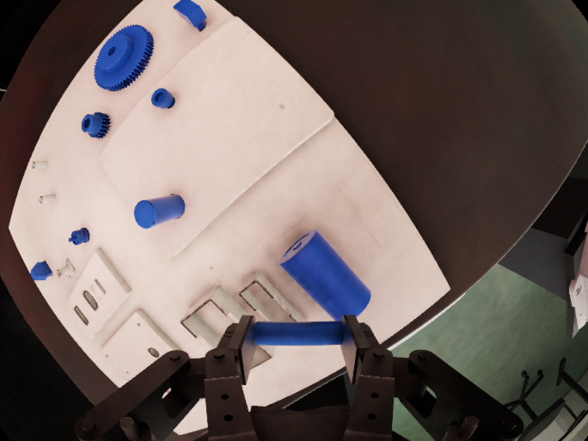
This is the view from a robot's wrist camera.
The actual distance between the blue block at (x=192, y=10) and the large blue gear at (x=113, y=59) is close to 7.4 cm.
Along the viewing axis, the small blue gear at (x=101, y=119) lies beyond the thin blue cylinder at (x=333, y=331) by 2.2 cm.
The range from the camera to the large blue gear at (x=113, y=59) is 12.7 cm.
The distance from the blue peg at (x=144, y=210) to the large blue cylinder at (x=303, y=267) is 9.6 cm.
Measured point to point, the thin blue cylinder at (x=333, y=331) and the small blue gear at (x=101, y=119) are 23.0 cm apart.
